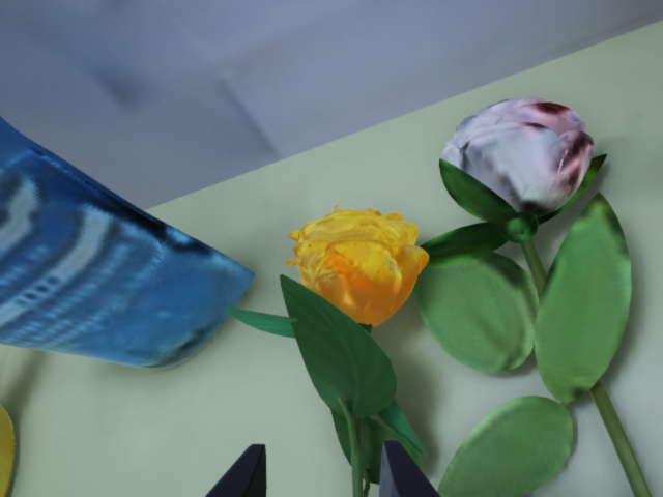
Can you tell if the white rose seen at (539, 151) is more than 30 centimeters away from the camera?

No.

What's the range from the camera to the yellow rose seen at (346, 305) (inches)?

Looks like 6.9 inches.

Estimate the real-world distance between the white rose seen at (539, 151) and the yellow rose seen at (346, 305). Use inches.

Somewhere around 3.1 inches.

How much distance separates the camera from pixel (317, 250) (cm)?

Pixel (317, 250) sits about 17.7 centimeters away.

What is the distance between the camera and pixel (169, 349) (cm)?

Maybe 24.6 centimeters.

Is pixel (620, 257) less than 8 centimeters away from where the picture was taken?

No.

